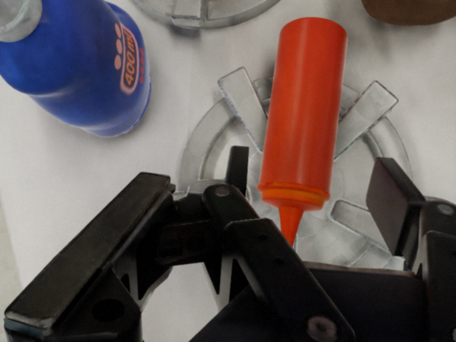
**Question:** How much should the claw move across and up or down to aim at the blue bottle at pixel x=86, y=53, in centimeters?
**Answer:** left: 9.2 cm, up: 4.3 cm

**Question:** to point at point x=141, y=10 how must the gripper move in left right and up down
(Unit: centimeters)
**Answer:** left: 9.4 cm, up: 5.1 cm

**Question:** How far from the tips of my gripper is the orange bottle at pixel x=294, y=156, in centimeters?
**Answer:** roughly 1.6 cm

**Question:** How far forward must the end effector still travel before its fingertips come level with the blue bottle at pixel x=86, y=53, in centimeters?
**Answer:** roughly 1.7 cm

**Question:** Shift the hand to face point x=316, y=110: how much over and up or down, in centimeters?
**Answer:** right: 0.7 cm, up: 1.6 cm

